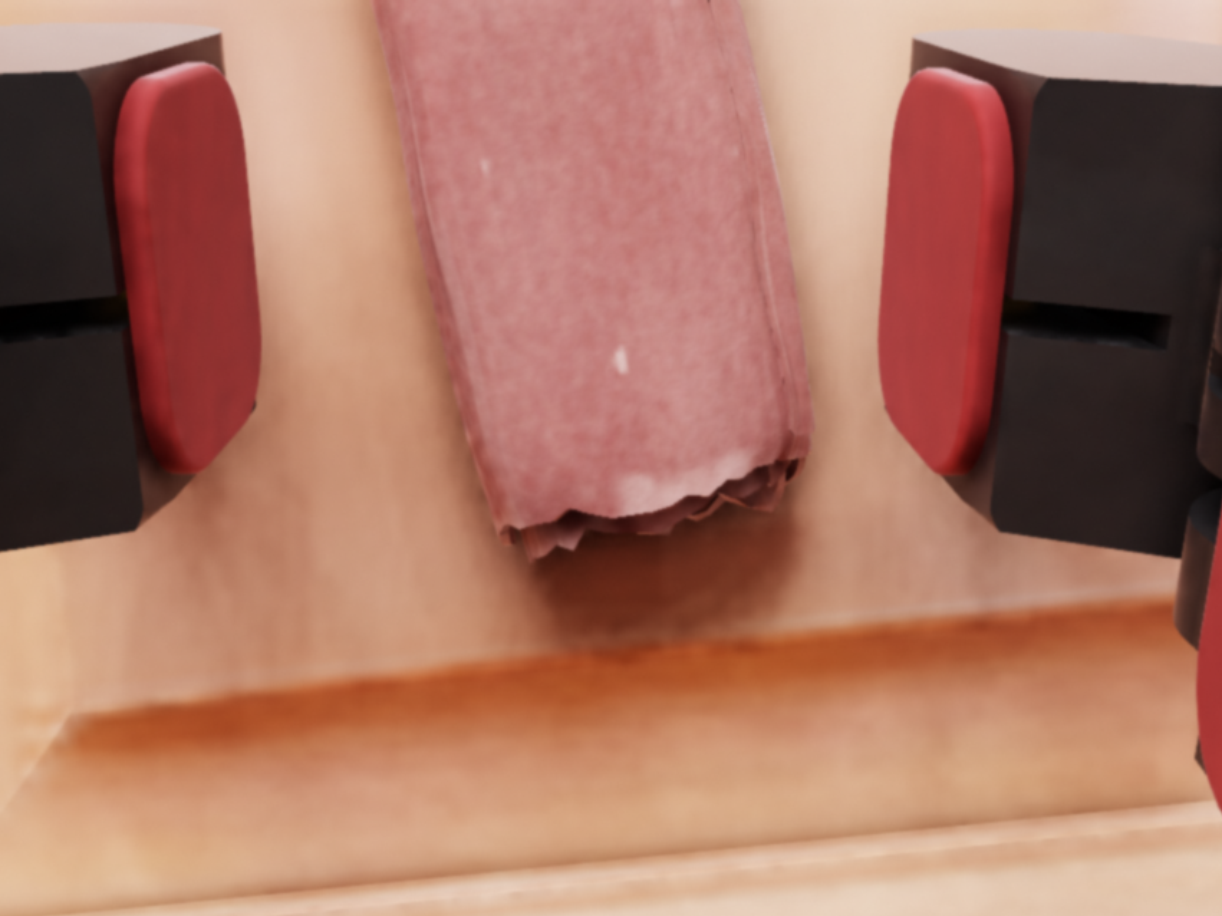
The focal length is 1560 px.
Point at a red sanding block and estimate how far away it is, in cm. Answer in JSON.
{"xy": [613, 184], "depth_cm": 15.9}
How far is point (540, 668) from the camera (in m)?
0.185
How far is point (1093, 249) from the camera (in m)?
0.124
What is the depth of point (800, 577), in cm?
18.4
